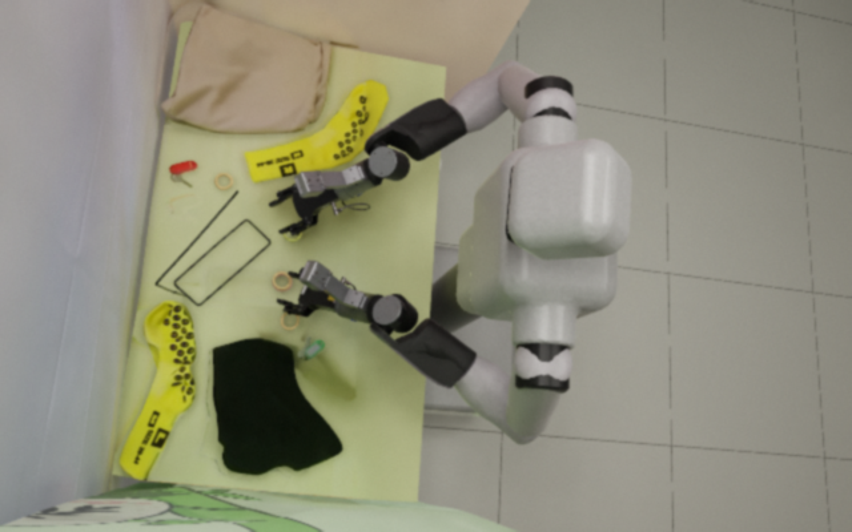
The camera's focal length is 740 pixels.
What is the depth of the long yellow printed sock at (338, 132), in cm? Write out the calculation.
Real size: about 35.5 cm
Edge pixels: (255, 182), (387, 103)
Apparent size = sqrt((387 - 255)^2 + (182 - 103)^2) = 154 px
Depth = focal length * real size / apparent size = 740 * 35.5 / 154 = 170.6 cm
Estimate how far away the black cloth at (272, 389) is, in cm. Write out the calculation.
Real size: about 25.7 cm
Edge pixels: (266, 339), (283, 466)
Apparent size = sqrt((283 - 266)^2 + (466 - 339)^2) = 128 px
Depth = focal length * real size / apparent size = 740 * 25.7 / 128 = 148.6 cm
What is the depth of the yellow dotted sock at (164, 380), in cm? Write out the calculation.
Real size: about 34.2 cm
Edge pixels: (148, 478), (178, 302)
Apparent size = sqrt((178 - 148)^2 + (478 - 302)^2) = 179 px
Depth = focal length * real size / apparent size = 740 * 34.2 / 179 = 141.4 cm
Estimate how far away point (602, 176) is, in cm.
94.3
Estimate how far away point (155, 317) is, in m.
1.456
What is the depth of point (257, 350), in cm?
149.5
